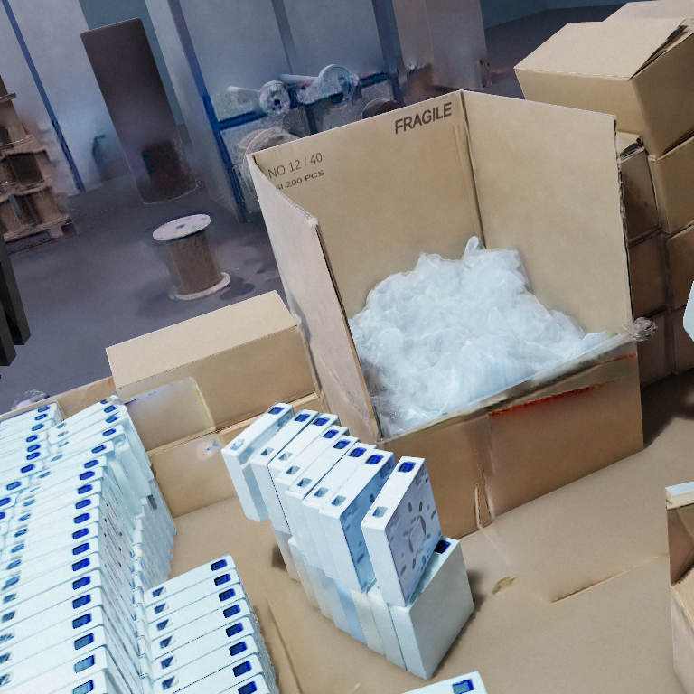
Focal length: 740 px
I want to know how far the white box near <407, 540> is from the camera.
Somewhere near 0.592 m.

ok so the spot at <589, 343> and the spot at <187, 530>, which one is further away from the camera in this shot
I think the spot at <187, 530>.

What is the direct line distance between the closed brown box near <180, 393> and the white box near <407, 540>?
About 0.372 m apart.

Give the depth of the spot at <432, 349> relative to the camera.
0.812 m, roughly.

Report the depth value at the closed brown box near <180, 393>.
Approximately 0.856 m.

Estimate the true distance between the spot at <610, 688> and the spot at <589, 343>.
It's about 0.318 m.

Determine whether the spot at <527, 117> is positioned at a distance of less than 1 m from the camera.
yes

